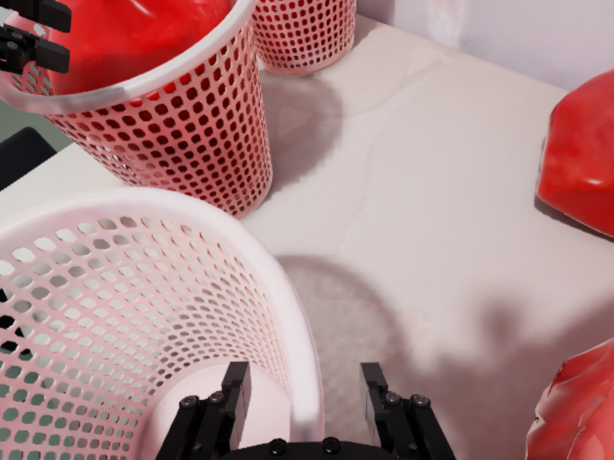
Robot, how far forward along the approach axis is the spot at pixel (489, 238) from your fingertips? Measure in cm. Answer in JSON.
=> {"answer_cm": 32.5}
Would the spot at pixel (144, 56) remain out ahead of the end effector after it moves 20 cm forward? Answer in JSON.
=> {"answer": true}
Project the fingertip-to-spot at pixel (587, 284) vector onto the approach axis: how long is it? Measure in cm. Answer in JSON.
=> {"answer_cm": 25.9}
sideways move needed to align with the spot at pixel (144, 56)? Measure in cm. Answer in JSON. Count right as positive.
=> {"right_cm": -16.0}
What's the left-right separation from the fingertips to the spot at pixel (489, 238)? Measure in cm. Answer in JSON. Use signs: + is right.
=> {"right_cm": 24.3}
